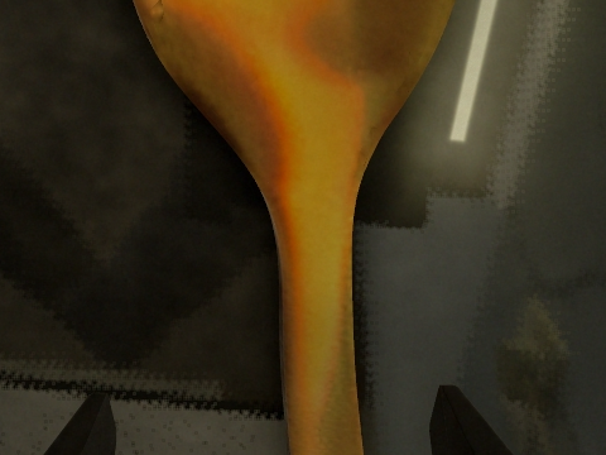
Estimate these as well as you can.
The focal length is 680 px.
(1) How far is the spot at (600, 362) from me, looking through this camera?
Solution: 19.5 cm
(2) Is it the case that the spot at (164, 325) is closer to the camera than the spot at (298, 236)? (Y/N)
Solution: N
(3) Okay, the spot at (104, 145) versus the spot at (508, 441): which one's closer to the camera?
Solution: the spot at (104, 145)
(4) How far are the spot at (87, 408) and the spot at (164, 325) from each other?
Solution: 7.4 cm
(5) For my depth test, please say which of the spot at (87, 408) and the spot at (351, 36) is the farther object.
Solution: the spot at (351, 36)
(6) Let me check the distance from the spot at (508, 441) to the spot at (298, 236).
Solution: 10.0 cm
